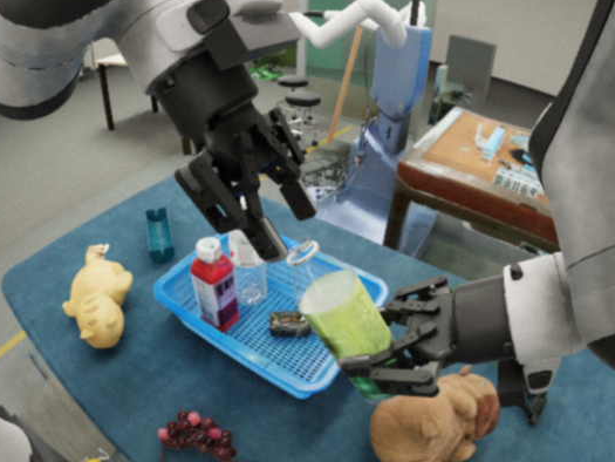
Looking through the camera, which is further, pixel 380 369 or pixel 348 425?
pixel 348 425

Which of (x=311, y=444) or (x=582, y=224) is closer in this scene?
(x=582, y=224)

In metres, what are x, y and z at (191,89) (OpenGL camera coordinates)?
(-0.083, 0.101, -0.247)

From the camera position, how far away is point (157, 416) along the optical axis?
514 millimetres

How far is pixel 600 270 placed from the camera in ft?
0.521

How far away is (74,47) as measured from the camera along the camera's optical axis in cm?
20.1

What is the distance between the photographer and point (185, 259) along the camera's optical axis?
66.3 cm

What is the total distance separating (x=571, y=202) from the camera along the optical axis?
0.593 feet

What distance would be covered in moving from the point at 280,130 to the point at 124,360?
510 mm

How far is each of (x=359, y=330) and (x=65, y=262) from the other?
779mm

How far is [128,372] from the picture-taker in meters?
0.574

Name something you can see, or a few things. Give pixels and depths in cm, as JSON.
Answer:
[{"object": "grapes", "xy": [190, 421], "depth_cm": 45.6}, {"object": "red bottle", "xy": [206, 278], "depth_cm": 57.1}, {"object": "yellow plush toy", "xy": [101, 328], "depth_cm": 55.7}, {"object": "blue basket", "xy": [226, 342], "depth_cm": 52.4}]

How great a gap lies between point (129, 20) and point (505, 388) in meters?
0.430

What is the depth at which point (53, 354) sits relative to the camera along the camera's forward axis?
57.5 cm

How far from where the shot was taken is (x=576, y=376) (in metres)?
0.578

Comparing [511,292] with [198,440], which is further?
[198,440]

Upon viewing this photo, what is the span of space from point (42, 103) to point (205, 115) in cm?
15.1

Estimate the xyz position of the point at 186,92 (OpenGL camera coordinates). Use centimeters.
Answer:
(-8.6, 9.9, -24.8)
